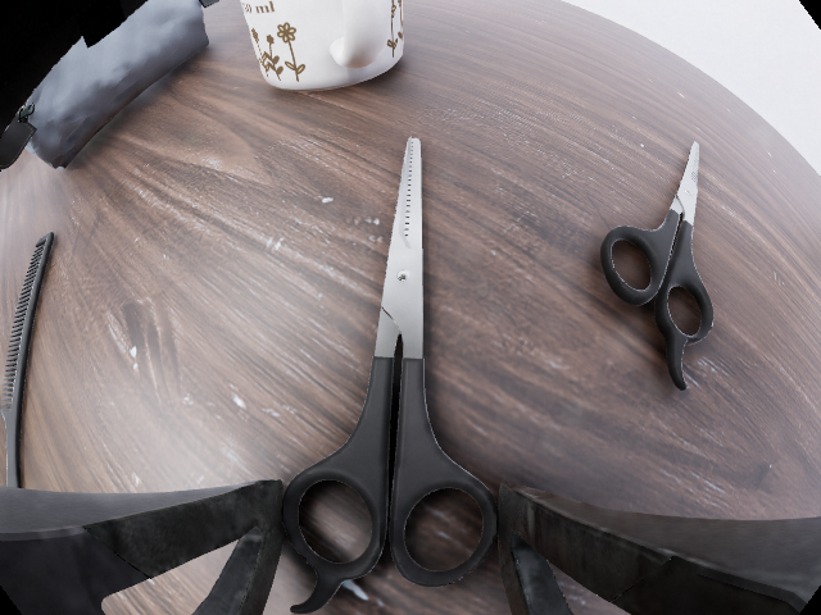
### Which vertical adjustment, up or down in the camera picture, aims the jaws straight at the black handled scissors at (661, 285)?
up

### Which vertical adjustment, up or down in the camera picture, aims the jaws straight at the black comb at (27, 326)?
up

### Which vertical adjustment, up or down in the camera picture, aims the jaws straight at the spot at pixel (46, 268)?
up

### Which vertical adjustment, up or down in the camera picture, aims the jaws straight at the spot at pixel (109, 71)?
up

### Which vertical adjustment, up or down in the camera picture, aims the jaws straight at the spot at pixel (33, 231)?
up

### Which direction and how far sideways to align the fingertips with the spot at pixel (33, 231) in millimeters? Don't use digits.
left by two hundred forty-nine millimetres

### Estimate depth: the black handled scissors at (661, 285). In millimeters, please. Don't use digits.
ninety-nine millimetres

